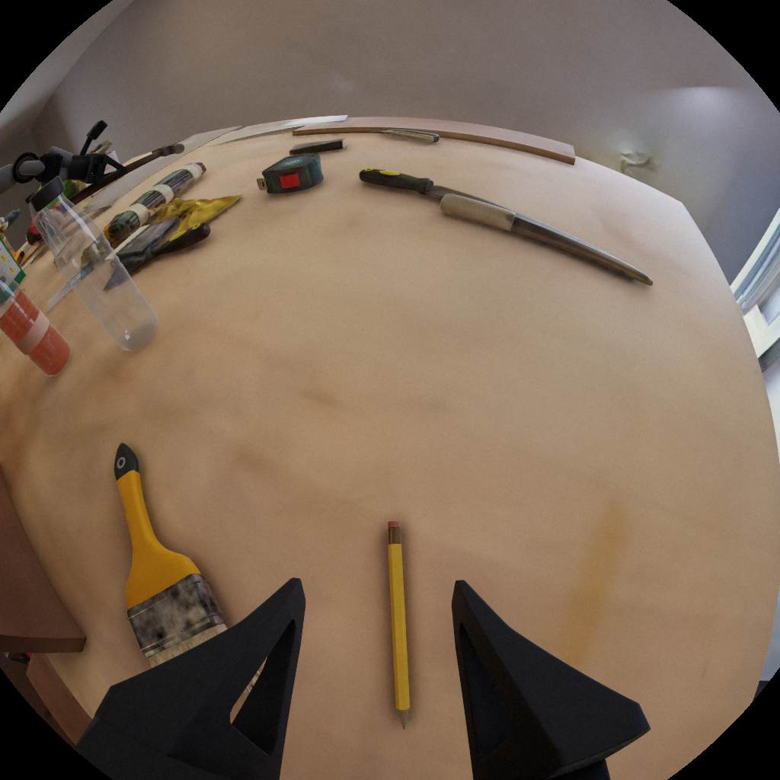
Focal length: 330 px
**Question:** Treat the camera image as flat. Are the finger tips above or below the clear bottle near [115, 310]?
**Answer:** Below

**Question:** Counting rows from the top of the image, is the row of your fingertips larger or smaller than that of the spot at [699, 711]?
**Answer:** Smaller

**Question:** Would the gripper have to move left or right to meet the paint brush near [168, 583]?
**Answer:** Left

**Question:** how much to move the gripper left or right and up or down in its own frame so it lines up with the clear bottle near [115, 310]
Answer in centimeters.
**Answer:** Left: 25.5 centimeters / up: 10.8 centimeters

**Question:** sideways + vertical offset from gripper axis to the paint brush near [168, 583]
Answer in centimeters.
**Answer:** Left: 13.7 centimeters / down: 6.5 centimeters

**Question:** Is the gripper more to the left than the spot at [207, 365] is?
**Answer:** No

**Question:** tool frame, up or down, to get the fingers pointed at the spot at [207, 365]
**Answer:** Up

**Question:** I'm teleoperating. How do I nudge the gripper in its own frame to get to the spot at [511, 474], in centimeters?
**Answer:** Right: 8.4 centimeters / down: 1.2 centimeters / forward: 10.4 centimeters

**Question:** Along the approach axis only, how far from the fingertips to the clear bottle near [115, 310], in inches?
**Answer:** Around 6.4 inches

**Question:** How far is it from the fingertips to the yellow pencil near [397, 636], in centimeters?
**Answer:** Around 8.2 centimeters

